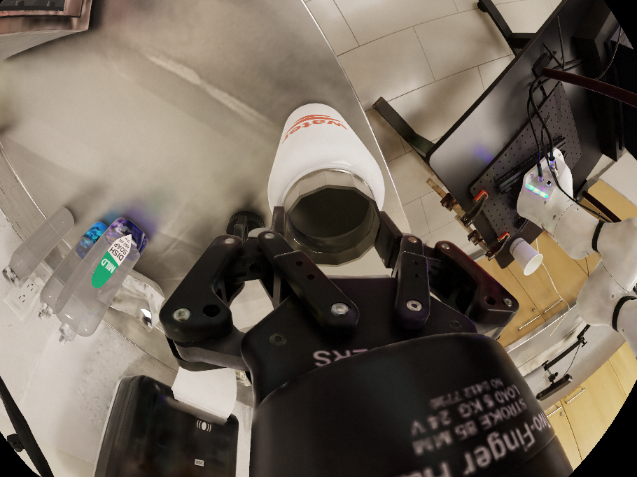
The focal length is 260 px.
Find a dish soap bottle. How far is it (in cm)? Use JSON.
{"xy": [97, 277], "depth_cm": 30.9}
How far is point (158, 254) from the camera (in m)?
0.48
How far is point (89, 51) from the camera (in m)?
0.25
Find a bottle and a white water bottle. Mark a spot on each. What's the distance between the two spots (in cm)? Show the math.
Bottle: at (64, 222), depth ~ 39.0 cm
White water bottle: at (320, 144), depth ~ 16.4 cm
Offset across the image ~ 54.0 cm
Depth offset = 39.0 - 16.4 = 22.6 cm
Distance = sqrt(offset across the image**2 + depth offset**2) = sqrt(54.0**2 + 22.6**2) = 58.5 cm
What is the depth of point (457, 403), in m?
0.03
